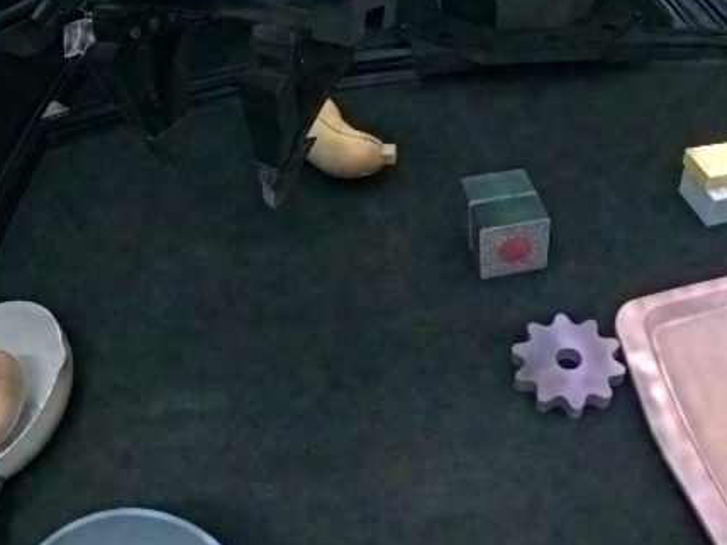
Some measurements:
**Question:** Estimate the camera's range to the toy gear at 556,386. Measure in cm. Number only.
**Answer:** 27.8

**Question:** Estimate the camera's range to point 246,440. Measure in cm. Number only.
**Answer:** 29.5

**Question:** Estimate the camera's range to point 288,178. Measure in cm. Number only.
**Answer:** 28.8

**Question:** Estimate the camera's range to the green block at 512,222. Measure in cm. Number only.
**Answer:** 31.5

